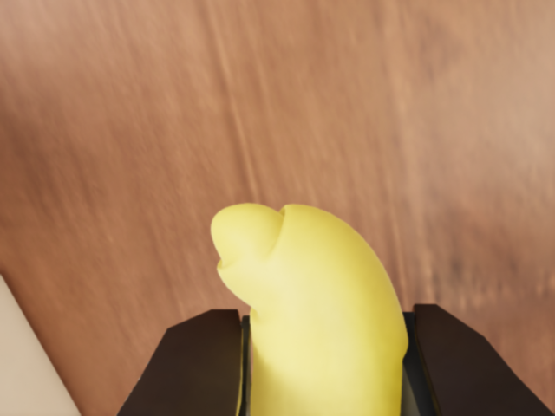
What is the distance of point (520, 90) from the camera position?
13.1cm

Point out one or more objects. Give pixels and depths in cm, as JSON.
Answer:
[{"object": "yellow banana", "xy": [316, 307], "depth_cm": 6.7}]

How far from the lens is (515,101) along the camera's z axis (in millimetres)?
132

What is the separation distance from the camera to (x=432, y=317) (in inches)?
3.20

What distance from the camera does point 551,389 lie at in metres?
0.165

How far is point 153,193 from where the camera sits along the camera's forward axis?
140 mm

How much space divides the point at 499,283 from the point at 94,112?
0.380 ft

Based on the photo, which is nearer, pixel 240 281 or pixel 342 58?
pixel 240 281

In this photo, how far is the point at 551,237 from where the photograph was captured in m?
0.146

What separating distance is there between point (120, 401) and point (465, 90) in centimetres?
13.1

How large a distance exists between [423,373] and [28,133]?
0.359 ft

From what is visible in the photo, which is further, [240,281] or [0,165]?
[0,165]

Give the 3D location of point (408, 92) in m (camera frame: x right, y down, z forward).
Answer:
(0.032, -0.028, 0.131)

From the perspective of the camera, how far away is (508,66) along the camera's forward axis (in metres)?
0.129

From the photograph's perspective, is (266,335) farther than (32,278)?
No

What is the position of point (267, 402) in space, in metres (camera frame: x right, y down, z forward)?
(-0.001, 0.027, 0.075)

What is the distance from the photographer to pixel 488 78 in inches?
5.13

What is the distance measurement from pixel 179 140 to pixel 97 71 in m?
0.025
